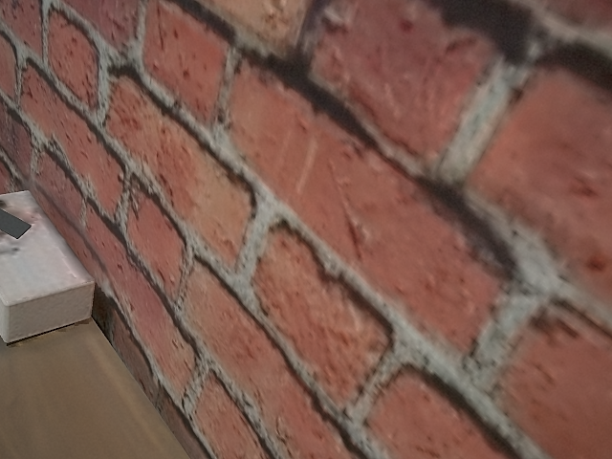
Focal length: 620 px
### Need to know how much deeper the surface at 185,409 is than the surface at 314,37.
about 17.3 cm

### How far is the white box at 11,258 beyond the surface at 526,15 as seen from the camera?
about 28.0 cm

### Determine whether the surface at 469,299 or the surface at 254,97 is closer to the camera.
the surface at 469,299

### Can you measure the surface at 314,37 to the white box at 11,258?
about 33.6 cm

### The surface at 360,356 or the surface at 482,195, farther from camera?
the surface at 360,356

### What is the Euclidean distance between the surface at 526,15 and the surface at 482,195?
about 6.4 cm

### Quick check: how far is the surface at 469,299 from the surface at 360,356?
about 7.3 cm

